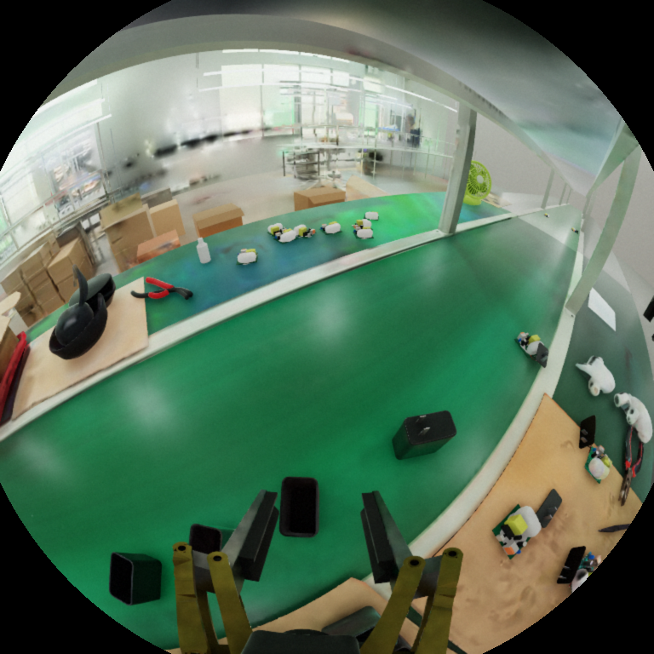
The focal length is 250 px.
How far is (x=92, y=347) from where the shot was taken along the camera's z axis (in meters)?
0.32

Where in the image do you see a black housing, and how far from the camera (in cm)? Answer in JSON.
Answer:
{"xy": [298, 509], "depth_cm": 20.0}

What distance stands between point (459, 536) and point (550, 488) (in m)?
0.14

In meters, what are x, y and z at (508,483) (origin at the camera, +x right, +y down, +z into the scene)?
(0.206, 0.177, 0.190)

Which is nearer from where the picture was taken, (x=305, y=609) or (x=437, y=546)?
(x=305, y=609)

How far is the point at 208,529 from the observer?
0.533 ft

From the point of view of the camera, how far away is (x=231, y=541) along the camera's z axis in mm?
86

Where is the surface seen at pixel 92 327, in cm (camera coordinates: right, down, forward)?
(-41.6, 0.1, 30.4)

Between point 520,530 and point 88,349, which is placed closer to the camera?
point 520,530

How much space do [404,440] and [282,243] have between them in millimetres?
503

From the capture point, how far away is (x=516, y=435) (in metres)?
0.23

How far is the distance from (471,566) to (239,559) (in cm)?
22.7

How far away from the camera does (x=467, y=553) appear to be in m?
0.14

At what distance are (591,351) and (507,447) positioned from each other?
1.269 ft

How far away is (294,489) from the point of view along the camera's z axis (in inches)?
8.50

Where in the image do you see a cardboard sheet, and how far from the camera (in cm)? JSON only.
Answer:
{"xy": [133, 329], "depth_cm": 35.9}

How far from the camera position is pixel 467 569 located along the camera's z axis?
0.13m

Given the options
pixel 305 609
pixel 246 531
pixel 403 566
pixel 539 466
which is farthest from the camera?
pixel 539 466

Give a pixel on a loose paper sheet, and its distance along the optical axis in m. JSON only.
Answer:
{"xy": [604, 312], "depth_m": 0.426}

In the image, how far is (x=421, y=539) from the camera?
0.17m

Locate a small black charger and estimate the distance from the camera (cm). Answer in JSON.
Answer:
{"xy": [424, 439], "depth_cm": 20.4}

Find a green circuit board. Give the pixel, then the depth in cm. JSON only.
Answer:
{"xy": [525, 344], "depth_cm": 35.0}
